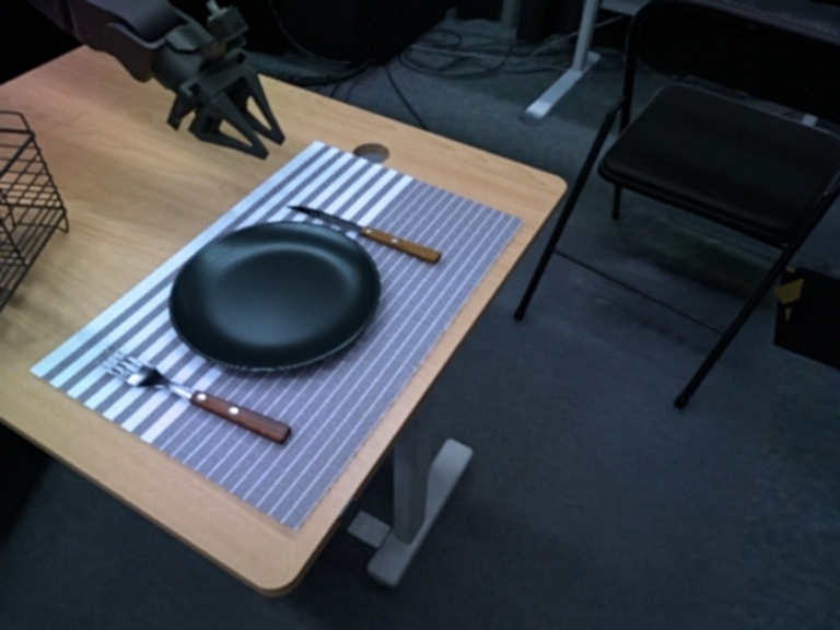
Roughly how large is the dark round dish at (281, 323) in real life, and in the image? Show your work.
Real span ≈ 21.1 cm
Edge pixels: (168, 296), (380, 296)
Span in pixels = 380 − 168 = 212 px
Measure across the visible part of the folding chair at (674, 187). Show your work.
Real span ≈ 43.5 cm
Edge pixels: (588, 153), (806, 240)
Span in pixels = √((806 − 588)² + (240 − 153)²) = 235 px
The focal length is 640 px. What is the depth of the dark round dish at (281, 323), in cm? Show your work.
Distance from the camera = focal length × real span ÷ span in pixels = 640 × 21.1 ÷ 212 = 63.7 cm
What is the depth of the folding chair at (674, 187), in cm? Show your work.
Distance from the camera = focal length × real span ÷ span in pixels = 640 × 43.5 ÷ 235 = 118.5 cm
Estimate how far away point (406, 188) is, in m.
0.803
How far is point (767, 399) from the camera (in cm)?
139.7
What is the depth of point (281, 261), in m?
0.698
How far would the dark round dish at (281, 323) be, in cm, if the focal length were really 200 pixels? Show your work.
Distance from the camera = focal length × real span ÷ span in pixels = 200 × 21.1 ÷ 212 = 19.9 cm
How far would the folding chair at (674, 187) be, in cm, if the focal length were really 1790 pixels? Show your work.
Distance from the camera = focal length × real span ÷ span in pixels = 1790 × 43.5 ÷ 235 = 331.3 cm
